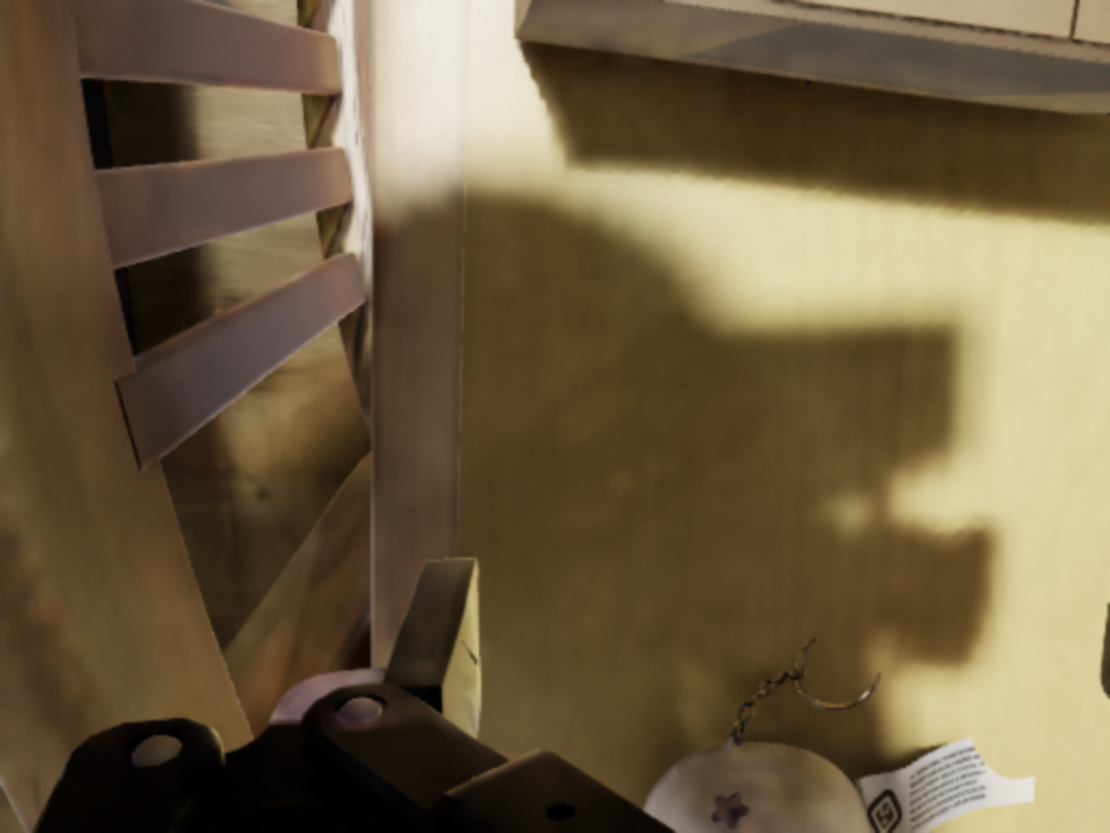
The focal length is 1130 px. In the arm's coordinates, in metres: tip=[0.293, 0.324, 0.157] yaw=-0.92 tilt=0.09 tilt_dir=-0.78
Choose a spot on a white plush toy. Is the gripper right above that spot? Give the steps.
White plush toy: at (781, 805)
Going straight down, the gripper lands at: (632, 357)
Gap right in the picture: about 0.034 m
Gap up in the picture: about -0.117 m
Picture right, in the arm's axes = (cos(yaw), sin(yaw)) = (cos(-0.92), sin(-0.92)) = (0.606, -0.796)
Picture up, in the arm's axes = (-sin(yaw), cos(yaw)) = (0.796, 0.606)
Move = gap right * picture right + gap up * picture up = 0.034 * (0.606, -0.796) + (-0.117) * (0.796, 0.606) = (-0.073, -0.098) m
Goal = tip + move = (0.293, 0.324) + (-0.073, -0.098) = (0.220, 0.226) m
Length of the move = sqrt((-0.073)^2 + (-0.098)^2) = 0.122 m
Lined up (within 0.02 m)? 0.122 >= 0.02, so no
